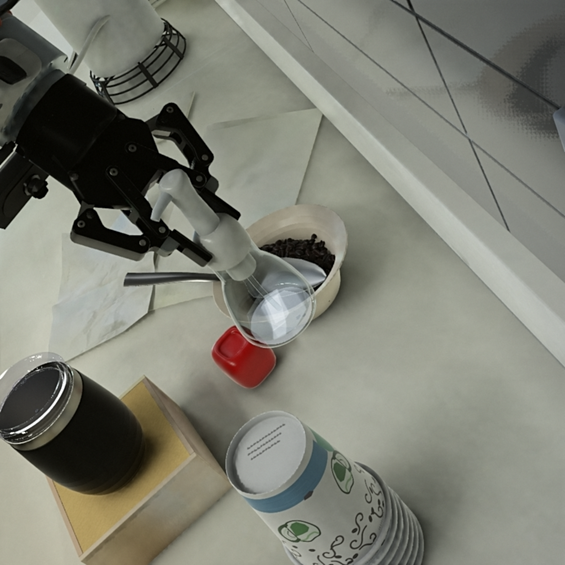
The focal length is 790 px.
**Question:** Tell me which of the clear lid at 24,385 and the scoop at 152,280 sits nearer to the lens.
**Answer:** clear lid

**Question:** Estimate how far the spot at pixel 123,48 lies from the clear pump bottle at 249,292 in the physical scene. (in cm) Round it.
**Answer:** 74

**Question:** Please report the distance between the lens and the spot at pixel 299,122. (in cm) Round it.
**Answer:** 102

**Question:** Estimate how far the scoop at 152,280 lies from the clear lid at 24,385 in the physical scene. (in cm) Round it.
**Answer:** 22

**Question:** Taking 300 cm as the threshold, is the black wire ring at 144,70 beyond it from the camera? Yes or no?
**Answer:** no

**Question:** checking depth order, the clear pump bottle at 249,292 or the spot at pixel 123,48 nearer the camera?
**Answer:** clear pump bottle at 249,292

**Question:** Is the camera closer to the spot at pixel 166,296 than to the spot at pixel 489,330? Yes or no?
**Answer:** no

